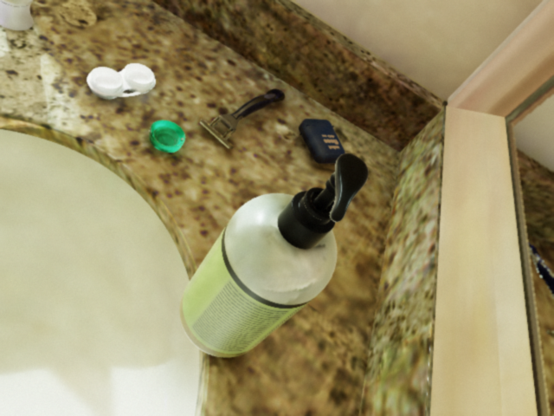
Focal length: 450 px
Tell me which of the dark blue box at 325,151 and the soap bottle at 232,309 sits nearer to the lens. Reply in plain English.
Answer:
the soap bottle
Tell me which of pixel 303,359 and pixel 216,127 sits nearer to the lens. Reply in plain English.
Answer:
pixel 303,359
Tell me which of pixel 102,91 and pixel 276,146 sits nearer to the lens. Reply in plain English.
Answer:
pixel 102,91
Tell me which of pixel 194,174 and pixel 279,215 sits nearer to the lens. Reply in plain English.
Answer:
pixel 279,215
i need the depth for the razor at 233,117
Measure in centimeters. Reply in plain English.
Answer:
It's about 43.4 cm away.
